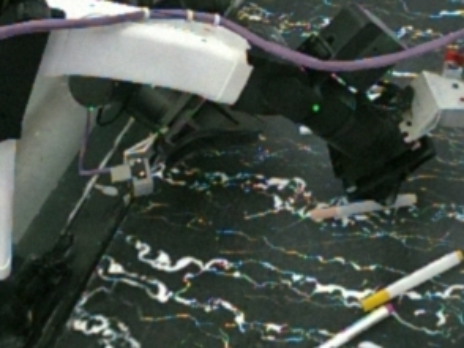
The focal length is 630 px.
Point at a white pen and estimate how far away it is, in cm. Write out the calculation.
Pixel: (445, 260)
Edge pixels: (388, 292), (462, 254)
Size in pixels = sqrt((462 - 388)^2 + (292 - 254)^2) = 83 px
Real size ≈ 9.2 cm
Distance from the camera = focal length * real size / size in pixels = 630 * 9.2 / 83 = 69.8 cm
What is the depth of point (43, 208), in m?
0.89
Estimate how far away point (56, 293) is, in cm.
76.3
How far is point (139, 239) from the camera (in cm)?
80.9
